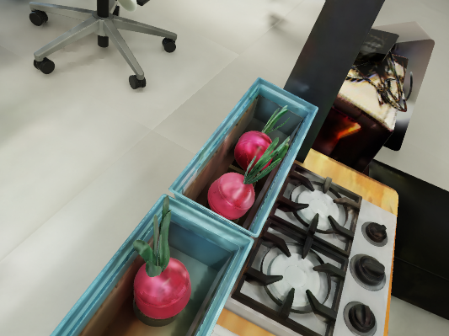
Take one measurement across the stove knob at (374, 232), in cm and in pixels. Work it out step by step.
True size ≈ 3.5 cm
Opposite edges: (365, 232), (386, 232)
Apparent size = 386 − 365 = 21 px
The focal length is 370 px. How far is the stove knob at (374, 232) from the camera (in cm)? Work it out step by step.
Depth = focal length × true size / apparent size = 370 × 3.5 / 21 = 61.7 cm
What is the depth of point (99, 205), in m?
1.165
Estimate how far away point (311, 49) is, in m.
0.562
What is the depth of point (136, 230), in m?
0.329
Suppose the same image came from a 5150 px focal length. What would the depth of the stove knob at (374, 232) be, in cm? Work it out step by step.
Depth = focal length × true size / apparent size = 5150 × 3.5 / 21 = 858.3 cm
